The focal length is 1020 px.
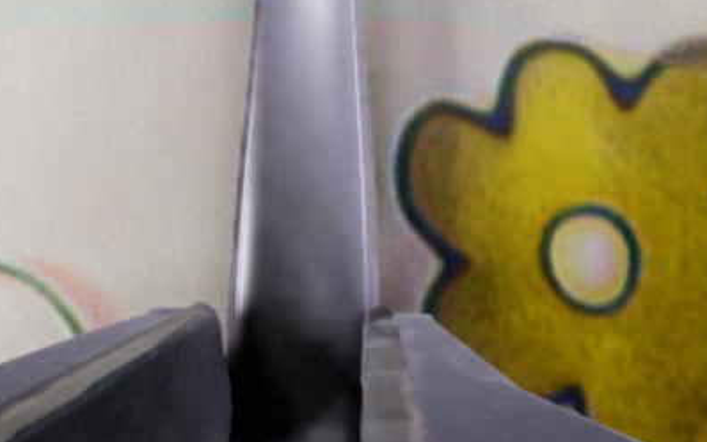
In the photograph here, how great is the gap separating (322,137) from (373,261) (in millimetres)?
13

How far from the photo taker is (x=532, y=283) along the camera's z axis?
11.4cm

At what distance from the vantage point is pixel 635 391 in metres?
0.110

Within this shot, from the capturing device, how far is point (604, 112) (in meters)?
0.115

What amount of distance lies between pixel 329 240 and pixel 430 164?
0.023m

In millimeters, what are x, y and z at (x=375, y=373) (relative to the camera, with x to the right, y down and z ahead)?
(1, 9, 61)

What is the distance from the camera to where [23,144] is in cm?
12.2

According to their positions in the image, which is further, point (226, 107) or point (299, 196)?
point (226, 107)

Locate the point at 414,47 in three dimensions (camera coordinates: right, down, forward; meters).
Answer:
(0.007, -0.021, 0.121)

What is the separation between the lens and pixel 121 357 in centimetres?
6.5

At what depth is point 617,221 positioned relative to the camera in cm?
11.3

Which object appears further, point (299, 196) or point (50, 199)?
point (50, 199)

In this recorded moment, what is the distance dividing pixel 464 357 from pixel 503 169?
0.052 metres

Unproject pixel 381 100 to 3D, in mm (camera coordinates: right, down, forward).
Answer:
(3, -14, 121)

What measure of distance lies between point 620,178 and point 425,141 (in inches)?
0.89

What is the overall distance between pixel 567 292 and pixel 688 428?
0.019 metres

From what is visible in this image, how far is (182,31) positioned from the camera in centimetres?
12.3

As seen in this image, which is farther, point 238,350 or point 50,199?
point 50,199

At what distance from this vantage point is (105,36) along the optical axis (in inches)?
4.87

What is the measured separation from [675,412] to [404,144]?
0.042 m

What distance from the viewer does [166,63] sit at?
123 millimetres
